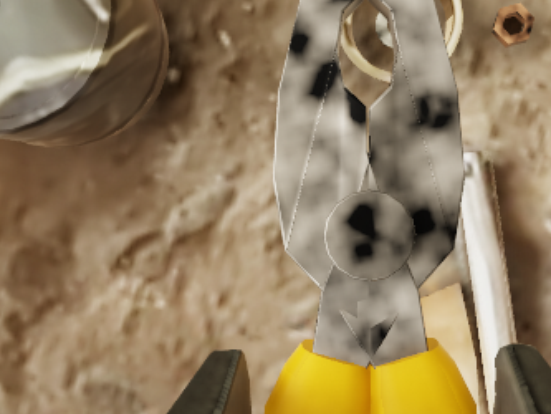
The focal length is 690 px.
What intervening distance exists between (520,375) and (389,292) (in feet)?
0.07

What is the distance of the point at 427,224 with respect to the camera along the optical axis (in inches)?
3.78

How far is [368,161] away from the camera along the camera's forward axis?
0.315 ft

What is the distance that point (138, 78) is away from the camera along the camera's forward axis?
22.7 centimetres

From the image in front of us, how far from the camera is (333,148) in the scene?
0.10m

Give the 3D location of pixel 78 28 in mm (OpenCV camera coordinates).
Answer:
(-53, -48, 198)

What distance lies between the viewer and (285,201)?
0.10 meters

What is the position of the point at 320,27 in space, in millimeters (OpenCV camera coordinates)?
(6, -25, 97)

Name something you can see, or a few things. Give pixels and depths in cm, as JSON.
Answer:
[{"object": "yellow handled pliers", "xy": [407, 391], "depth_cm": 9.6}, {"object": "copper coloured small nut", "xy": [527, 28], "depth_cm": 24.3}]

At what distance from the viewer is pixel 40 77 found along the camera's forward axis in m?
0.20

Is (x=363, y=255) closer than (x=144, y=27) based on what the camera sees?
Yes

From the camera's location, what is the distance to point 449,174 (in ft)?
0.31

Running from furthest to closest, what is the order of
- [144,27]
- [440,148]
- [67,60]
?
[144,27] → [67,60] → [440,148]

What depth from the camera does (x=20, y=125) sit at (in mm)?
199

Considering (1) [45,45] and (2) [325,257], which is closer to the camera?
(2) [325,257]
